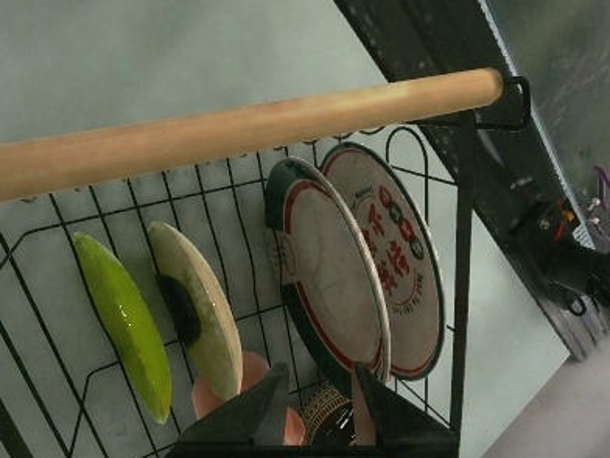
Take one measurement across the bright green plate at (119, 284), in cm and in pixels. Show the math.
Real size ≈ 12.3 cm
Opposite edges: (87, 235), (169, 406)
Size in pixels = √((169 - 87)² + (406 - 235)²) = 190 px
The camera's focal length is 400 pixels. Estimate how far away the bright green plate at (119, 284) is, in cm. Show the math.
Distance from the camera = focal length × real size / size in pixels = 400 × 12.3 / 190 = 25.9 cm
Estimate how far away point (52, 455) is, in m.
0.384
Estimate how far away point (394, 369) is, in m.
0.338
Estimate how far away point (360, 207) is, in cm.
35.6
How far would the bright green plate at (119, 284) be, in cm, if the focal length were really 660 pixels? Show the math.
Distance from the camera = focal length × real size / size in pixels = 660 × 12.3 / 190 = 42.7 cm
